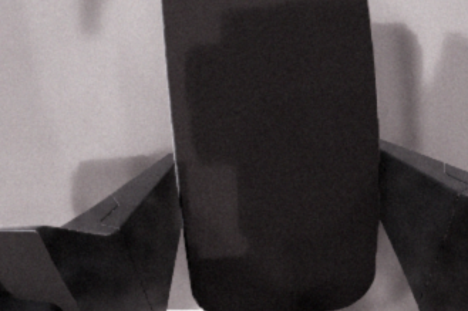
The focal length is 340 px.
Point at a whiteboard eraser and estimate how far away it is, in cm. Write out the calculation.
Location: (266, 217)
Endpoints: (169, 116), (378, 98)
Size in the image = √((378 - 169)² + (116 - 98)²) = 210 px
Real size ≈ 5.5 cm
Distance from the camera = focal length × real size / size in the image = 340 × 5.5 / 210 = 8.9 cm
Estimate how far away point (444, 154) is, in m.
0.118
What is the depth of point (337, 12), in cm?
8.2
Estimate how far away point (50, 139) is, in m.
0.122
